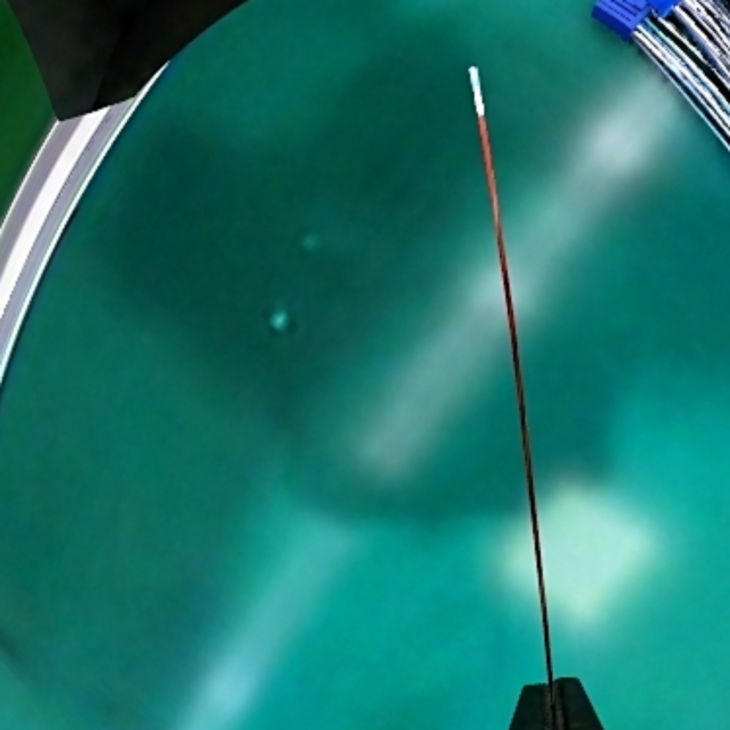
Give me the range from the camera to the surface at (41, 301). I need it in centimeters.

21 centimeters

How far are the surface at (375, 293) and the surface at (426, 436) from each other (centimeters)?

5 centimeters

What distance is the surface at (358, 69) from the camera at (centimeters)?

17 centimeters

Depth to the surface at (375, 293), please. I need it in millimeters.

171 millimeters

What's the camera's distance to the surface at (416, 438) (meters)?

0.17 meters

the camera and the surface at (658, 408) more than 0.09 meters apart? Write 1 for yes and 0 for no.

1

